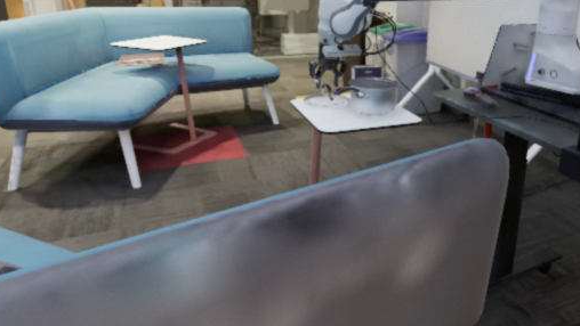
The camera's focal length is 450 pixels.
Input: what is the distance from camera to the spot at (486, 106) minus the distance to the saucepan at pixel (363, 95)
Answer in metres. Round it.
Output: -0.4
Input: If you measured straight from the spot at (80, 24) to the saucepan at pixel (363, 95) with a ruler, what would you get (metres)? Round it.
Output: 2.1
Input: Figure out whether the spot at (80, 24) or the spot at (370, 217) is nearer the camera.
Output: spot at (370, 217)
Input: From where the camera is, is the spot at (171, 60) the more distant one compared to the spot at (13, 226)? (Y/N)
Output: Y.
